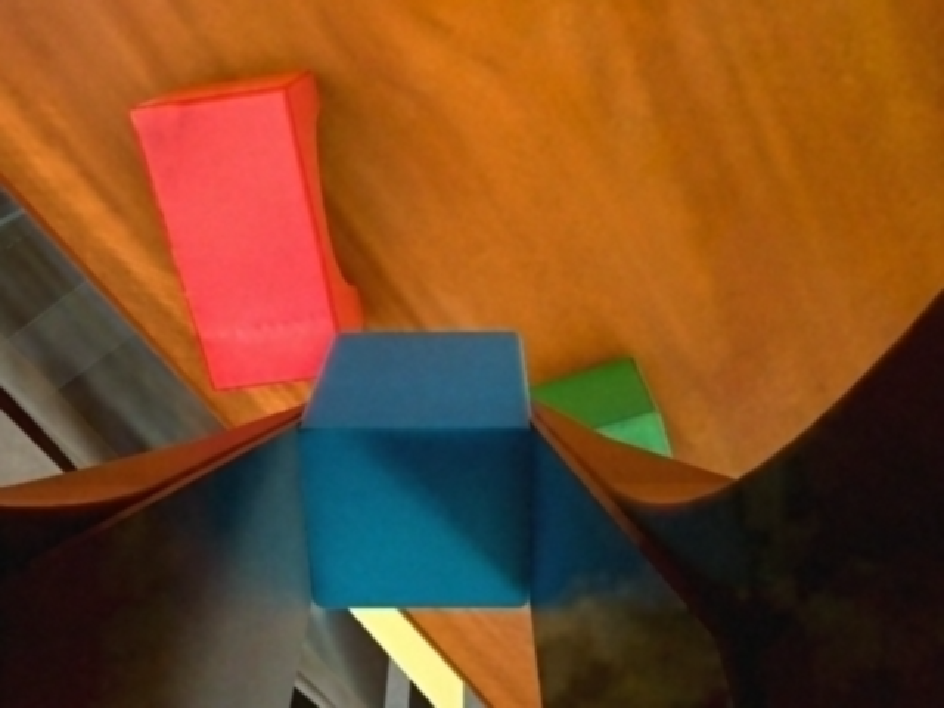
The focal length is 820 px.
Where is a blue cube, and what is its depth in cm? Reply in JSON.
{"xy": [424, 425], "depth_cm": 10.0}
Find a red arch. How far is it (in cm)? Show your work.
Position in the image: (229, 154)
Edges: (219, 82), (280, 383)
Size in the image = sqrt((280 - 219)^2 + (383 - 82)^2) = 307 px
Real size: about 6.2 cm
Distance from the camera = focal length * real size / size in the image = 820 * 6.2 / 307 = 16.6 cm
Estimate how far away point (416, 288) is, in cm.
20.4
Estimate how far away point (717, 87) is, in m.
0.18
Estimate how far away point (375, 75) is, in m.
0.18
